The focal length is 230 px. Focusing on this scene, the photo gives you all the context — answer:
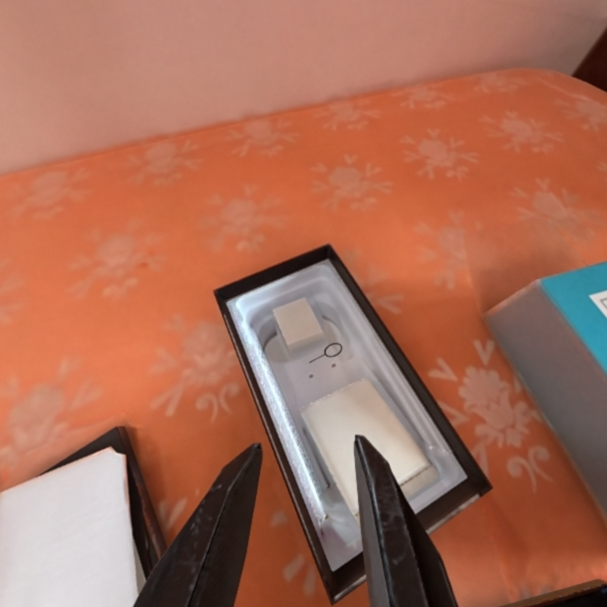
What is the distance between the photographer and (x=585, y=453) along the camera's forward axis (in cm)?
13.3

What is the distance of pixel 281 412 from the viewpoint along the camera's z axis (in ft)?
0.487

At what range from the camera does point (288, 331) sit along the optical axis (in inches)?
6.64

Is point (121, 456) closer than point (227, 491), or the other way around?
point (227, 491)

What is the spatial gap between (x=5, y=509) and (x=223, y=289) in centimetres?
19.9

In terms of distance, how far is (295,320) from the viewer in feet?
0.566

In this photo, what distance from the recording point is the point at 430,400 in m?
0.125

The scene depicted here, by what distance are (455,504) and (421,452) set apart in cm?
2.8

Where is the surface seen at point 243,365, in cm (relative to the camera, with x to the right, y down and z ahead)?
(-3.6, 4.4, 14.4)

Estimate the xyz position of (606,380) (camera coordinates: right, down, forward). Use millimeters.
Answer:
(186, 51, 119)

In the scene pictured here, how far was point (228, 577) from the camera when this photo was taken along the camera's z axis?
5.4 centimetres

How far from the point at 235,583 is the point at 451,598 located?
56mm

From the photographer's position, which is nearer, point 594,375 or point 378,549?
point 378,549

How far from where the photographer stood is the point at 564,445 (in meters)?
0.146

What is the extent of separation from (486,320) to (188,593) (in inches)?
10.09

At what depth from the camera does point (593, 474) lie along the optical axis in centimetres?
13.0

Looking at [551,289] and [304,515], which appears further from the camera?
[551,289]
